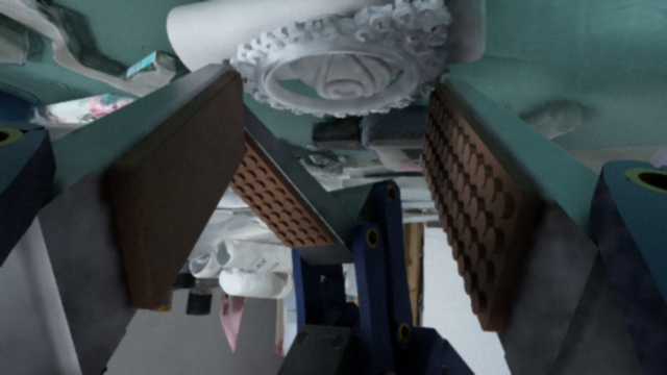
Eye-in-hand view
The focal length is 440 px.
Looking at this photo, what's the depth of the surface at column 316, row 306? Approx. 5.8 inches.
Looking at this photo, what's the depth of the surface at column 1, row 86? Approx. 6.8 inches.
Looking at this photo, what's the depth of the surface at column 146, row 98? Approx. 2.7 inches.
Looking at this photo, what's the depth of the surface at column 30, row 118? Approx. 7.8 inches.
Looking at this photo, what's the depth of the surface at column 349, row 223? Approx. 5.2 inches.
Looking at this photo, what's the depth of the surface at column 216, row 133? Approx. 3.0 inches.
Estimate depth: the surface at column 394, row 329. Approx. 5.3 inches.
